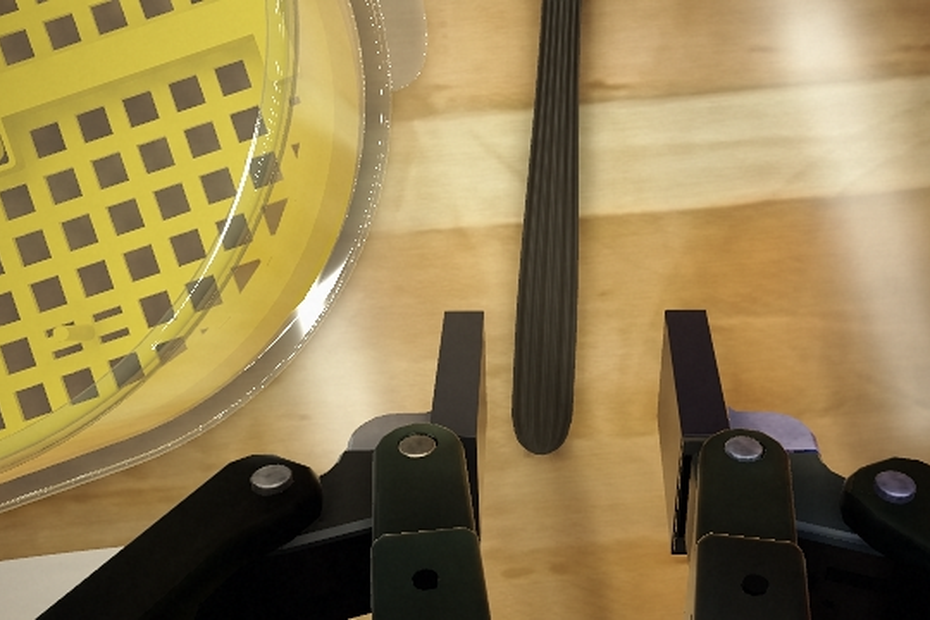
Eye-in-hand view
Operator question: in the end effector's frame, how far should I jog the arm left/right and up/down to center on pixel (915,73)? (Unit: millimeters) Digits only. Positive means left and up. [-83, 26]
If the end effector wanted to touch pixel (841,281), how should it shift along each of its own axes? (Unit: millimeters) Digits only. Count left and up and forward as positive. [-65, -17, 63]
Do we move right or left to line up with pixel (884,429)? right
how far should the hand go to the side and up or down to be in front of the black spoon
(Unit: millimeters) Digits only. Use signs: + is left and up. [3, 1]
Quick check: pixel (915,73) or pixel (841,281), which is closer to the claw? pixel (841,281)
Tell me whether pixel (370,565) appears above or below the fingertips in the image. below
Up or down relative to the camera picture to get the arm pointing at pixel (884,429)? down
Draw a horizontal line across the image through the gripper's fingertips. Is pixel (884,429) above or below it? below
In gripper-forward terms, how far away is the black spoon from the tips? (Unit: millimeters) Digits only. 66
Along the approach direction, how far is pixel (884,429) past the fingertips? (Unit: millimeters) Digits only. 46
